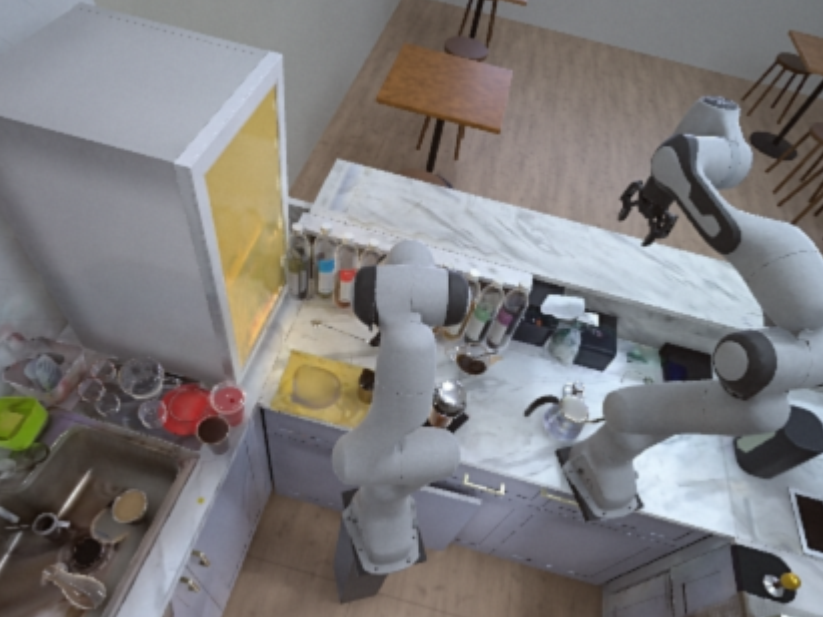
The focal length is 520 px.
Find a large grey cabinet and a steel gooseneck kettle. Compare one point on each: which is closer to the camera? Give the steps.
Large grey cabinet: pixel (119, 123), depth ≈ 90.9 cm
Steel gooseneck kettle: pixel (573, 415), depth ≈ 144.9 cm
Comparison: 90.9 < 144.9
Closer to the camera: large grey cabinet
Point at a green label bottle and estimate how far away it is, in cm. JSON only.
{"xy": [483, 305], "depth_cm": 150.9}
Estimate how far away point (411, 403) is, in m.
0.91
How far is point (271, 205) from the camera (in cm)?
132.3
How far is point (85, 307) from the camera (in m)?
1.30
